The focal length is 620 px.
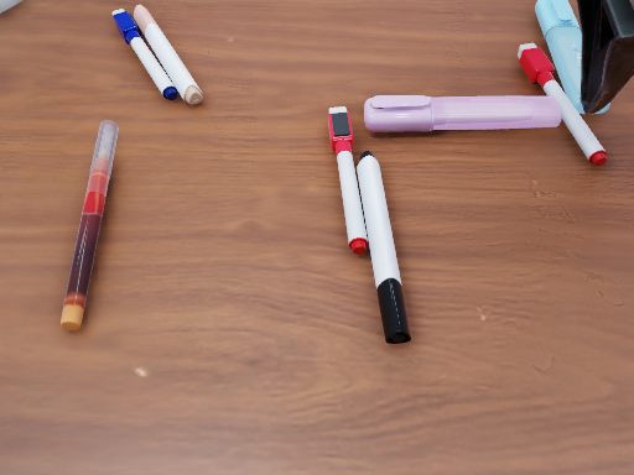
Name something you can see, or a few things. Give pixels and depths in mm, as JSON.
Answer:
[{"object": "light purple highlighter cap", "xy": [414, 118], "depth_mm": 375}, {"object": "white marker", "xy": [591, 154], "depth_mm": 358}, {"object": "pen", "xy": [79, 271], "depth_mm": 313}]

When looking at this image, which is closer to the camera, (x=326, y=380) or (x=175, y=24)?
(x=326, y=380)

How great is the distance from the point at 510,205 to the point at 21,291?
267mm

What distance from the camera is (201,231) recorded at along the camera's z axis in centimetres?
34.1

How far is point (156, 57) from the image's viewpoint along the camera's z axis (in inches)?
17.63

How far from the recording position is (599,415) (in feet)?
0.877

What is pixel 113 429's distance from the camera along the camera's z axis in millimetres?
271

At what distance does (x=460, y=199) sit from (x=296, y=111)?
0.409 feet

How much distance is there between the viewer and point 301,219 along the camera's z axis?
1.130 feet

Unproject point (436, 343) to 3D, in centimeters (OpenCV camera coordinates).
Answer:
(5.7, 5.0, 29.2)

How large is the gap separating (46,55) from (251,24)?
153 millimetres

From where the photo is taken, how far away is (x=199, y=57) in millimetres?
446

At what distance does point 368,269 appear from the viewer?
32.1 cm

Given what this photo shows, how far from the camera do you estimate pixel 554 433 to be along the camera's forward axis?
0.263m

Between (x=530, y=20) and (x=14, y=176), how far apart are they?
376mm

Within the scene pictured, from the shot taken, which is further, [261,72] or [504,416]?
[261,72]

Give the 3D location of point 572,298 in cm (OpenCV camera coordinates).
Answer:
(12.7, 3.0, 30.5)

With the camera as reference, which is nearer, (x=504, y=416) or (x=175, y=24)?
(x=504, y=416)
